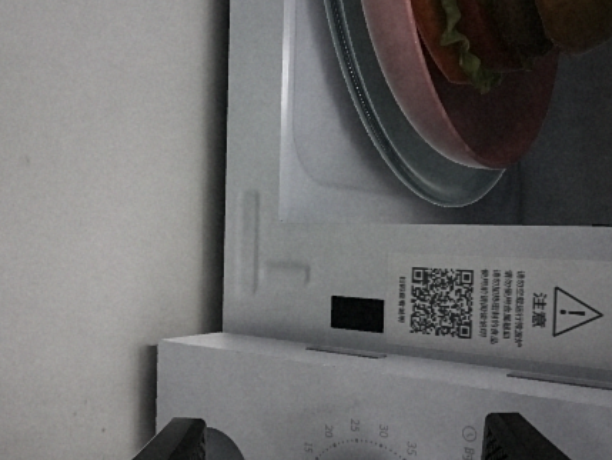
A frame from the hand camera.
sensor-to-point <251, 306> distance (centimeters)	28.8
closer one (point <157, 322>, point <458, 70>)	point <157, 322>
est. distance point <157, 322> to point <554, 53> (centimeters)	28.9
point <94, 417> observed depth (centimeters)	26.8
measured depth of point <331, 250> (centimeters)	26.6
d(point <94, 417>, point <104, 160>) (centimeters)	9.6
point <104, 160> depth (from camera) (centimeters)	27.1
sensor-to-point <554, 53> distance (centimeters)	43.0
